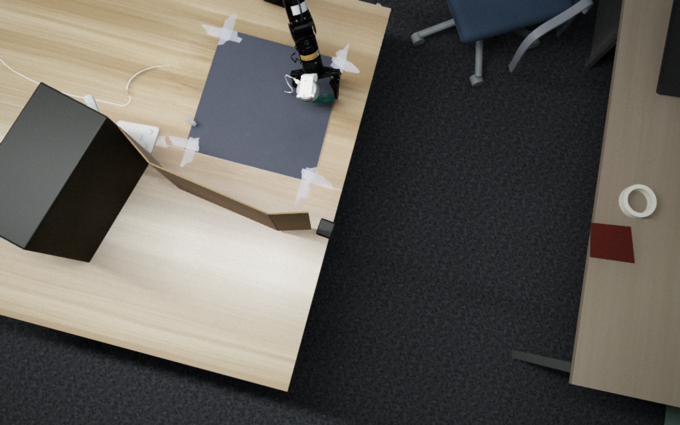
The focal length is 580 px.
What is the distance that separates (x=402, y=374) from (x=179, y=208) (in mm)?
1174

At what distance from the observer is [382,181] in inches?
97.63

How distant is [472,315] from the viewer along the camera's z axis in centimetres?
239.5

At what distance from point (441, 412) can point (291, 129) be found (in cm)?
132.2

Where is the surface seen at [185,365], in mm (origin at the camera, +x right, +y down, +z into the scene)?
(-622, 617, 2334)

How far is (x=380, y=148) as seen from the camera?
250.4 centimetres

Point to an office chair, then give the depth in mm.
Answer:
(473,28), 2137 mm

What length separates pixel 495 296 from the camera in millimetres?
2410

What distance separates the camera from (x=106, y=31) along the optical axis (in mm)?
1801

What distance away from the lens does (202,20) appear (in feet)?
5.953

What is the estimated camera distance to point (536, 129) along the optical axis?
253.5cm

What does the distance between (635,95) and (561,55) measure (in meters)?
0.863

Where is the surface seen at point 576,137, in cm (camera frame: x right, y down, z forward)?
(103.3, -32.7, 253.3)

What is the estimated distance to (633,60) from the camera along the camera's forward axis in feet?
5.990

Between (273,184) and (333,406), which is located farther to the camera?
(333,406)

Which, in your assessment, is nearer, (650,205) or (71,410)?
(650,205)

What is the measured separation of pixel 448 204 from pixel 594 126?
2.443ft
